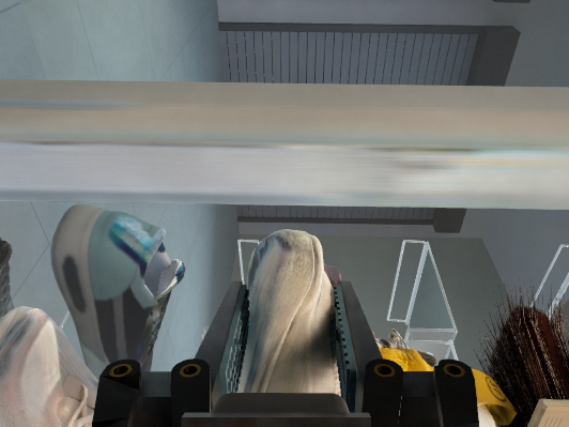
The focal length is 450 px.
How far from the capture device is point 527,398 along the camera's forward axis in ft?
0.799

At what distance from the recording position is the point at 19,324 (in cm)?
27.6

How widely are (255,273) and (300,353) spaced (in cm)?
5.5

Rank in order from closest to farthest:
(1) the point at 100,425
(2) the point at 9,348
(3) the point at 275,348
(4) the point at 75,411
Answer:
(1) the point at 100,425 → (3) the point at 275,348 → (2) the point at 9,348 → (4) the point at 75,411

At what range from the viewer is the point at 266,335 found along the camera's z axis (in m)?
0.163

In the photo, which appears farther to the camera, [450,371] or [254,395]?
[450,371]

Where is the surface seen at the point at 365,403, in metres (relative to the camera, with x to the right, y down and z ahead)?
(0.021, 0.050, 0.115)

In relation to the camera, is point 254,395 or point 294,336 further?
point 294,336

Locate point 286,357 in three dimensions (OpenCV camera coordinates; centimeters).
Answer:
(0.1, 5.3, 16.3)

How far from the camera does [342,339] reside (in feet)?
0.510

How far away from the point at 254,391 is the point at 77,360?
212 millimetres

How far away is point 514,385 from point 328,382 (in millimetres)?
148

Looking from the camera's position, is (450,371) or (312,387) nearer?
(450,371)

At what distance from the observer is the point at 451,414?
0.364 feet

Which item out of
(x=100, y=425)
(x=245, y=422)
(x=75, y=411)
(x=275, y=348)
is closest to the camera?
(x=245, y=422)

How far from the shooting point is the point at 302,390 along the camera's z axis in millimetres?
168

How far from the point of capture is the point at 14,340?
0.269 m

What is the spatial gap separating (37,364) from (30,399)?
0.021 m

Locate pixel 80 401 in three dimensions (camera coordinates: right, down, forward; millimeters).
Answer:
(-141, 131, 312)

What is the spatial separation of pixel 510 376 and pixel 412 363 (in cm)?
7.2

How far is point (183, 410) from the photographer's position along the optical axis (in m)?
0.114

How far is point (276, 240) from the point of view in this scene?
18.6cm

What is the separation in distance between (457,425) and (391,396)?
0.057 feet
